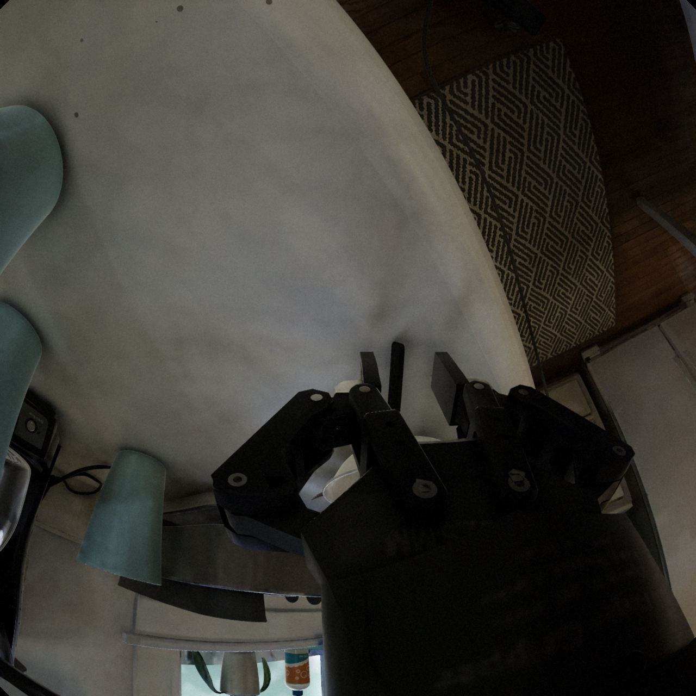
Prompt: Is the black power cord at (57, 480) nearer the camera than the black measuring spoon at (399, 353) is? Answer yes or no.
Response: no

Prompt: which of the blue cup at (135, 540) and the surface at (482, 470) does the camera see from farther away
Response: the blue cup at (135, 540)

Prompt: the depth at the potted plant at (241, 673)?
Response: around 426 millimetres

Prompt: Quick one: depth of the soap bottle at (299, 662)?
Response: around 546 millimetres

